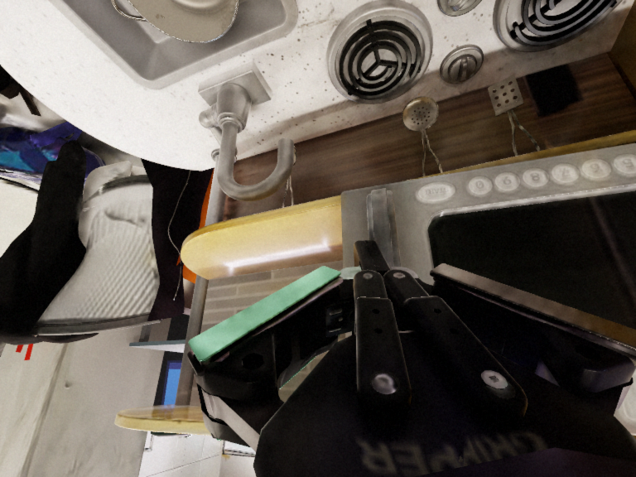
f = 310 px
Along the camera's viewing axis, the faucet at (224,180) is 14 inches out.
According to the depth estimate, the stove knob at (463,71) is 16 inches from the camera.
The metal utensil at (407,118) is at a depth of 16 inches.
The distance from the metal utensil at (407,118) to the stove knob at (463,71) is 4 inches.
